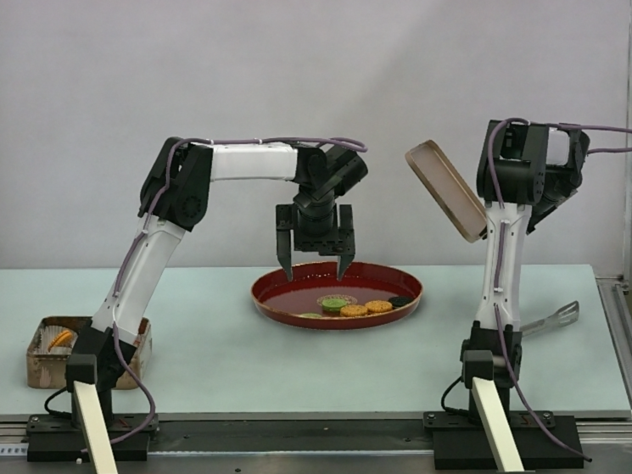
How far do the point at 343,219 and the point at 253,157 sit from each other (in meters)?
0.294

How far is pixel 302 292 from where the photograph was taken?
4.588 m

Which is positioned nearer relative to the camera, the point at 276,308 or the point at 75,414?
the point at 75,414

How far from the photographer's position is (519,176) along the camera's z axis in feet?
12.845

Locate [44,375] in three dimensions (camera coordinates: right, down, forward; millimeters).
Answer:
(-437, 223, 4155)

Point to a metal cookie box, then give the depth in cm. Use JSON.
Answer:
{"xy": [32, 363], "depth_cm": 415.3}

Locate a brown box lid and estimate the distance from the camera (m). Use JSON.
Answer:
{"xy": [444, 189], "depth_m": 4.351}

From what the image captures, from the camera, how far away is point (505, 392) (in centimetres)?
392.9

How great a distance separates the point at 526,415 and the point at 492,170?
38.8 centimetres

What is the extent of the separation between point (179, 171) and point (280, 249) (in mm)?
345

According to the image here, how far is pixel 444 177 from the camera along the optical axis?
439.1 centimetres

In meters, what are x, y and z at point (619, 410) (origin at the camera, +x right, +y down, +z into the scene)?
(0.477, 0.273, 4.054)

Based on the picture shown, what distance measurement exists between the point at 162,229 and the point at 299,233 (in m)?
0.354

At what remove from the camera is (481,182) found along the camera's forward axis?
3.934 metres

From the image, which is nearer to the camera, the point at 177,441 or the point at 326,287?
the point at 177,441

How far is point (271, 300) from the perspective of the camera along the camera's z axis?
454.8 cm

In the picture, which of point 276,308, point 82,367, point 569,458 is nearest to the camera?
point 82,367

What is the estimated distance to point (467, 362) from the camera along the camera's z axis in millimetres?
3225

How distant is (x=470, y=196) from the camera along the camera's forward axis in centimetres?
443.5
